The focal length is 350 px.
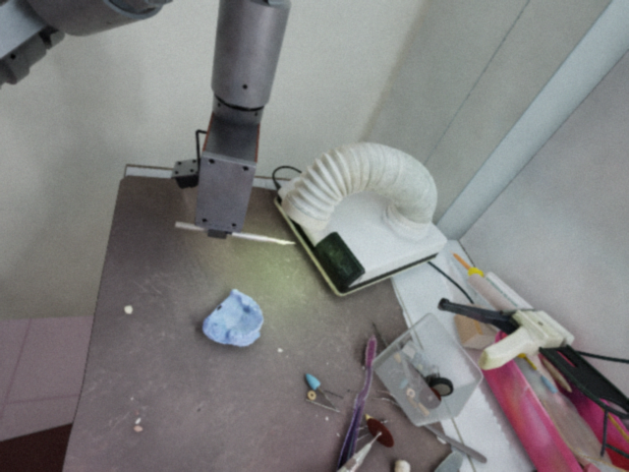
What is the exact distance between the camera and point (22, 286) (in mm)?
990

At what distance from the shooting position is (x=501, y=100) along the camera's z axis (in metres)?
0.511

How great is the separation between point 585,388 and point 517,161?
32.9cm

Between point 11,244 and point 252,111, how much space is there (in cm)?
89.4

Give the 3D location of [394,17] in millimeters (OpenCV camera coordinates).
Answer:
(150, -408, 663)

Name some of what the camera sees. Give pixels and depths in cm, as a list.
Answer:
- cream dispensing gun (519,321): 45.5 cm
- purple toothbrush (351,440): 37.1 cm
- blue dental cast (241,312): 43.6 cm
- metal carving instrument (243,236): 45.4 cm
- white dust extractor (348,229): 50.9 cm
- clear plastic bur container (409,389): 39.4 cm

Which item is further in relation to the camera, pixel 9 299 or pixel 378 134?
pixel 9 299

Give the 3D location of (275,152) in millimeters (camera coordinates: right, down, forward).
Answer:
(-92, -196, 837)

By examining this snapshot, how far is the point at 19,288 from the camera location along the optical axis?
3.258 feet

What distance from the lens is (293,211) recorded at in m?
0.420

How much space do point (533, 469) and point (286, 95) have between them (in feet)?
2.372

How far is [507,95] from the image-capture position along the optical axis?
0.502 metres

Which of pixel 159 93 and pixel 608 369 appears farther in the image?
pixel 159 93

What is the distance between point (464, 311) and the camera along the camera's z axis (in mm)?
470

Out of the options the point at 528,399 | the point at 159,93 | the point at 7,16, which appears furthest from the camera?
the point at 159,93

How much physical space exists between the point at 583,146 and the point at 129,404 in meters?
0.631

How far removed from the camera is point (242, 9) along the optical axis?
24.9 cm

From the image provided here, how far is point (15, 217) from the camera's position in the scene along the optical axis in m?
0.813
